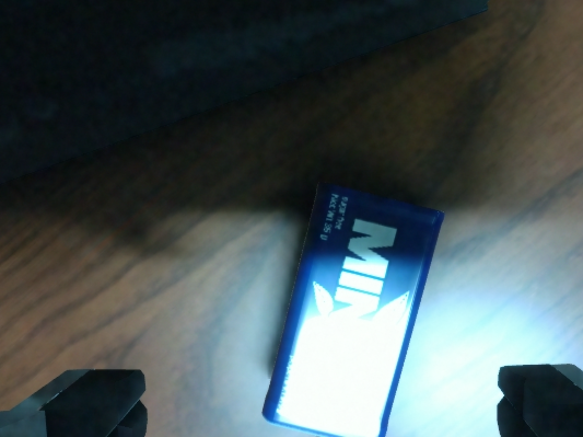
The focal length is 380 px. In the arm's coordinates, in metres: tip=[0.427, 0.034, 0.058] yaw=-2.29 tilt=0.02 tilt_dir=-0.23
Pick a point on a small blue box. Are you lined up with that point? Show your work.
Small blue box: pixel (385, 265)
Going straight down, the gripper lands at: (325, 339)
Gap right in the image ≈ 0.019 m
Gap up in the image ≈ 0.023 m
Image right, in the arm's axes = (cos(yaw), sin(yaw)) = (cos(-2.29), sin(-2.29)) = (-0.659, -0.752)
Image up, in the arm's axes = (-sin(yaw), cos(yaw)) = (0.752, -0.659)
Move = gap right × image right + gap up × image up = 0.019 × (-0.659, -0.752) + 0.023 × (0.752, -0.659) = (0.005, -0.029) m
Goal = tip + move = (0.427, 0.034) + (0.005, -0.029) = (0.432, 0.005) m
Length of the move = √(0.005² + (-0.029)²) = 0.029 m
Lined up (within 0.02 m)? 0.029 ≥ 0.02, so no
